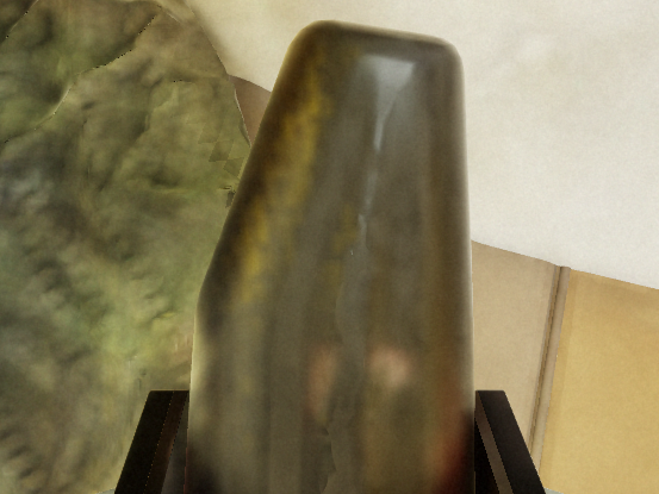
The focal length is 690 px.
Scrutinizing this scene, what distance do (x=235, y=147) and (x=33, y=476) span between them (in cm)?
18.2

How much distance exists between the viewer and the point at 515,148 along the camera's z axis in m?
0.33

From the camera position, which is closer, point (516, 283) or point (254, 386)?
point (254, 386)

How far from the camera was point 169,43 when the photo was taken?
32.4 centimetres

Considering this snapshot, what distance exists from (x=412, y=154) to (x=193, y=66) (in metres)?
0.24

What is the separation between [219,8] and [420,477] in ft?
0.97

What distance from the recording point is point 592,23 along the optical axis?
0.915ft

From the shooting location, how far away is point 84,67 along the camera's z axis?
31.7 centimetres

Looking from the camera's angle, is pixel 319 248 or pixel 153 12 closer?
pixel 319 248

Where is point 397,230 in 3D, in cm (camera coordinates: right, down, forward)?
(1.2, -0.3, 12.0)

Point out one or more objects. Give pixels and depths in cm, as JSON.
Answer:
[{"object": "dark elongated block", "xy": [331, 260], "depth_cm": 11.7}]

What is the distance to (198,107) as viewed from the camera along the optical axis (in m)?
0.33

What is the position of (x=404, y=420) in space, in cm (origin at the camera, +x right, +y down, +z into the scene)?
(1.2, 2.9, 11.4)

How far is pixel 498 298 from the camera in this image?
1.242 ft

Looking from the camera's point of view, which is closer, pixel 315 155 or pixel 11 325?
pixel 315 155

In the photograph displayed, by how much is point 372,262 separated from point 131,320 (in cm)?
22.0

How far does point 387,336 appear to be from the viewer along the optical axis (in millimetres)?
116

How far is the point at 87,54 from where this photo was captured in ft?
1.05
